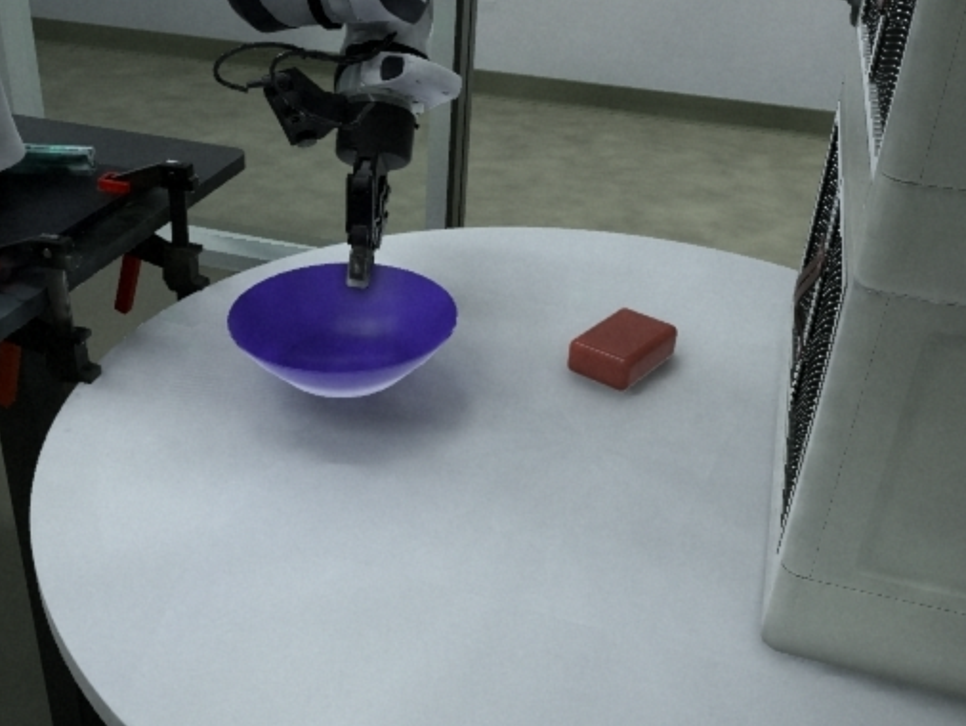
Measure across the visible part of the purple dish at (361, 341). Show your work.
Physical size ≈ 19.4 cm
Edges: (229, 329), (453, 329)
Size in pixels = 453 − 229 = 224 px
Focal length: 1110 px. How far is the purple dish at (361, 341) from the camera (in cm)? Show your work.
Distance from the camera = focal length × physical size / size in pixels = 1110 × 19.4 / 224 = 96.1 cm
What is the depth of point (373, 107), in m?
1.03
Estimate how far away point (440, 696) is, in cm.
69.5
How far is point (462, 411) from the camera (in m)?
0.98
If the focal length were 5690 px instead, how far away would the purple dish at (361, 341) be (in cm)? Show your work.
Distance from the camera = focal length × physical size / size in pixels = 5690 × 19.4 / 224 = 492.8 cm
